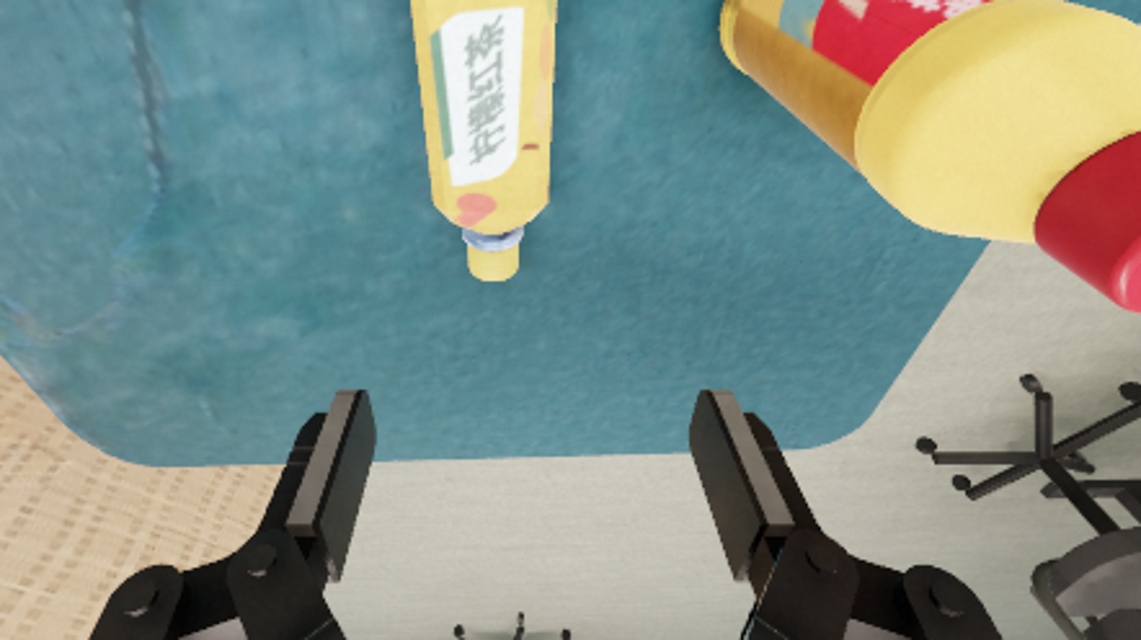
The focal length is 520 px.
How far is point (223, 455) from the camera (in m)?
0.468
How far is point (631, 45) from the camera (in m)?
0.258
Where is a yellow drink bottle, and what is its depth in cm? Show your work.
Pixel: (502, 14)
Endpoints: (413, 24), (554, 24)
Apparent size = 554 - 413 = 141 px
True size ≈ 5.4 cm
Depth = focal length × true size / apparent size = 520 × 5.4 / 141 = 19.9 cm
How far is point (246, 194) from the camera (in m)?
0.305
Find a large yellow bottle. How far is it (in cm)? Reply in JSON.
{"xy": [1018, 86], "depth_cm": 11.7}
